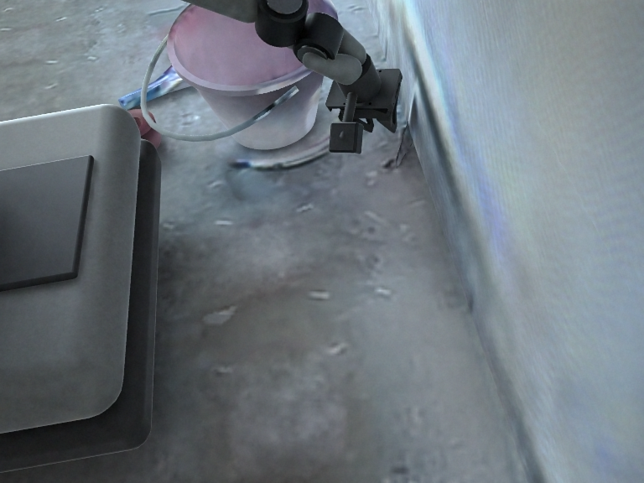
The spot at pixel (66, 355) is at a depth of 25.6 inches.
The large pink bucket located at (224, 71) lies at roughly 44.9 inches from the camera.
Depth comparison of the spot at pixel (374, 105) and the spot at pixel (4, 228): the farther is the spot at pixel (374, 105).
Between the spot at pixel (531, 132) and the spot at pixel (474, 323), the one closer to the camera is the spot at pixel (531, 132).
